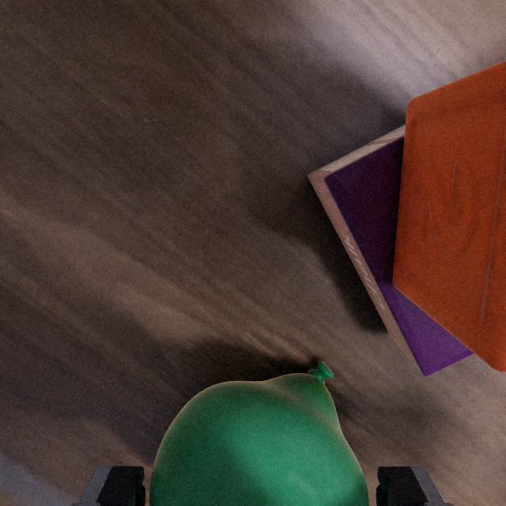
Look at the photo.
In the left-right direction, the surface at (391, 114) is displaced from the claw by 4.6cm right.
The Euclidean distance from the gripper fingertips to the surface at (207, 100) is 13.2cm.
Counting only the direction the gripper points, the surface at (224, 329) is ahead of the jaw tips by 3.2cm.
The side offset from the fingertips to the surface at (224, 329) works out to 1.4cm left.
